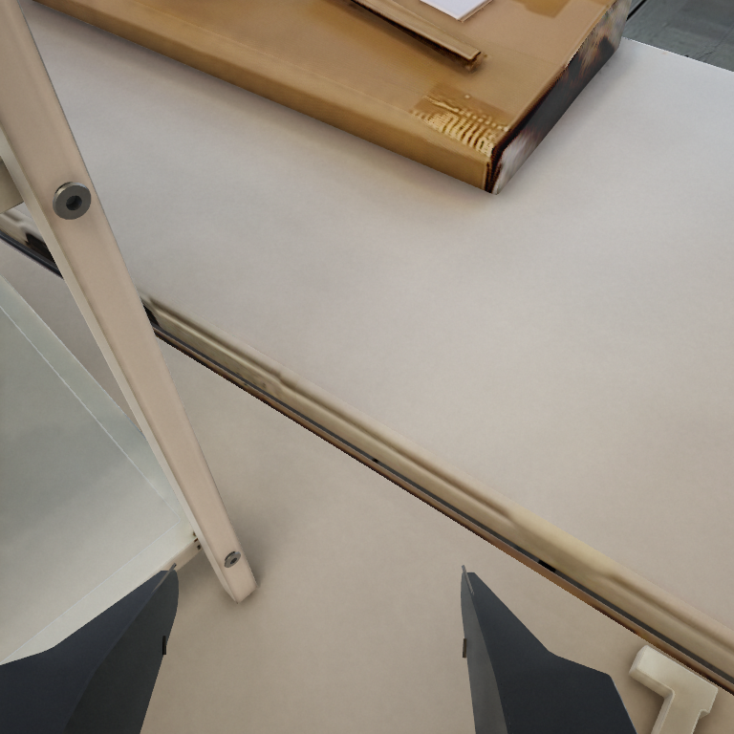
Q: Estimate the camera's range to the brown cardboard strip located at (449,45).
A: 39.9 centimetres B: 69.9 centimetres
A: B
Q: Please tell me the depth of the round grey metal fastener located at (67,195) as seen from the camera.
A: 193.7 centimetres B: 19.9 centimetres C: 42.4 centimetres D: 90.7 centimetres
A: B
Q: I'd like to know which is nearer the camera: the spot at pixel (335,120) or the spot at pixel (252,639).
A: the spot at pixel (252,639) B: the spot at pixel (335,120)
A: A
